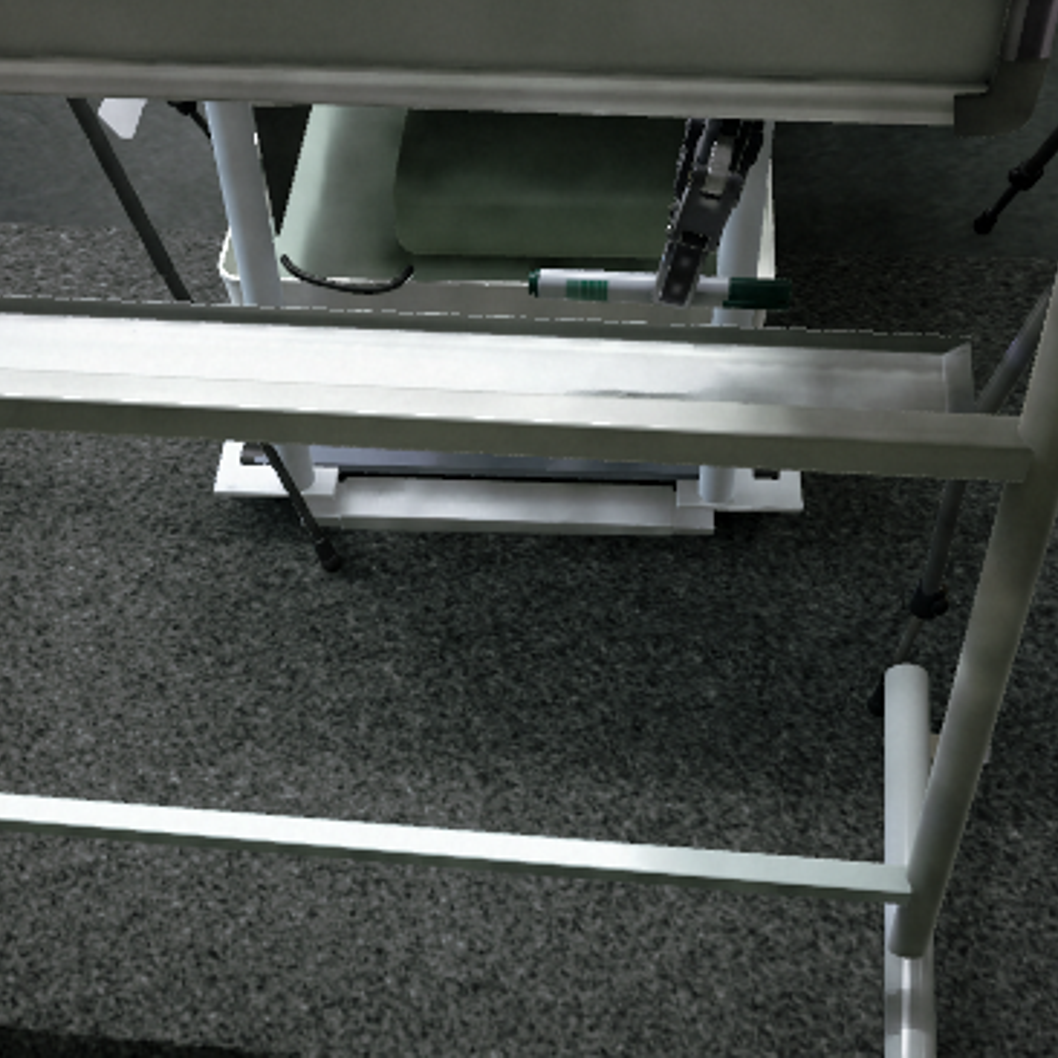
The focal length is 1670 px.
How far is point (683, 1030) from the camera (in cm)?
138.4
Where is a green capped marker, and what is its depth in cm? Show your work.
Position in the image: (643, 293)
Edges: (529, 283), (652, 288)
Apparent size = sqrt((652 - 529)**2 + (288 - 283)**2) = 123 px
Actual size ~ 6.8 cm
Distance = focal length * actual size / apparent size = 1670 * 6.8 / 123 = 92.3 cm
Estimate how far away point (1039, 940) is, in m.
1.420
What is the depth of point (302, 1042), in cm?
139.4
